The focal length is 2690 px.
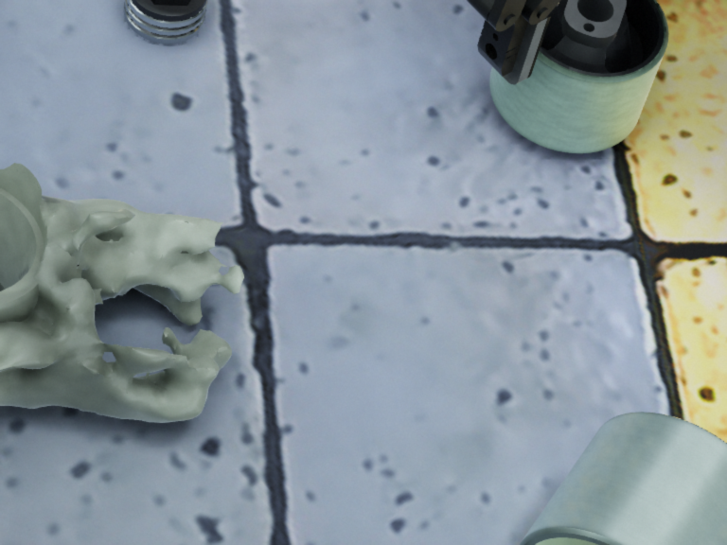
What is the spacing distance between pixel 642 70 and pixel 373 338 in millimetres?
148

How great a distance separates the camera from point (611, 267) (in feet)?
3.411

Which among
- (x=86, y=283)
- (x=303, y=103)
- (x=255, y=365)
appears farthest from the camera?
(x=303, y=103)

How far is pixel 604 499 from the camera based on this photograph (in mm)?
895

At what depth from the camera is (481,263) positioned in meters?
1.030

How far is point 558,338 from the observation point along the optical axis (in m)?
1.015

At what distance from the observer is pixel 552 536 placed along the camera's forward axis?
896mm

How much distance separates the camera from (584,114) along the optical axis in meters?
1.041

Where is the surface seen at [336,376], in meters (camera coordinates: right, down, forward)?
(-0.010, 0.038, 0.988)

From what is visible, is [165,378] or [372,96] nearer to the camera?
[165,378]

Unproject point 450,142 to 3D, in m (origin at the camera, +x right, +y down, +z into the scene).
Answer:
(0.034, -0.051, 1.063)

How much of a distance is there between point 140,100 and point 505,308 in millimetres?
165

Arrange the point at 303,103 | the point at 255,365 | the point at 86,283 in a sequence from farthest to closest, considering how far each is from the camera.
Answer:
the point at 303,103
the point at 255,365
the point at 86,283

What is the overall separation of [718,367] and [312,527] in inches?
6.97

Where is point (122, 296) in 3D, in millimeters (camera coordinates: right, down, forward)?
(-89, 9, 993)

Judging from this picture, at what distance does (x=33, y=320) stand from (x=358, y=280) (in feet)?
0.481

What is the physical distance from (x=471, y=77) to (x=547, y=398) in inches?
6.11

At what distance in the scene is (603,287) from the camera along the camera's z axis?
103.3cm

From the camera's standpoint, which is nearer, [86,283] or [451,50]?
[86,283]

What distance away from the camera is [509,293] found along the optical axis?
1.024m

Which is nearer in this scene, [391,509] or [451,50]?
[391,509]

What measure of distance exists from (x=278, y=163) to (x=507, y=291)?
0.103 m

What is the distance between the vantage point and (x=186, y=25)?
1.061 m
